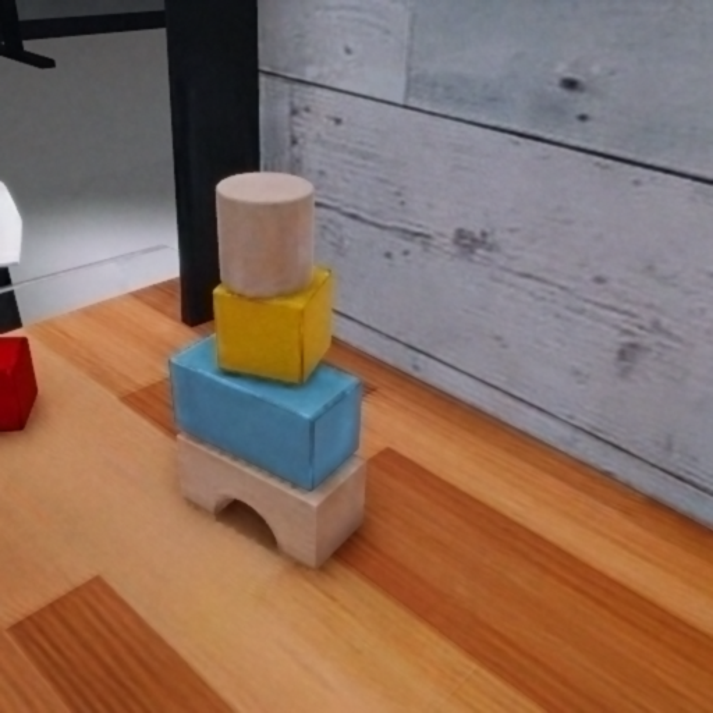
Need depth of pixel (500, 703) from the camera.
21.6 cm
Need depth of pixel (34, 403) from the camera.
33.1 cm
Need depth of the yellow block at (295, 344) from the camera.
23.5 cm
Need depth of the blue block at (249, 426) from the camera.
24.6 cm
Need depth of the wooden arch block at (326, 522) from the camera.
24.9 cm
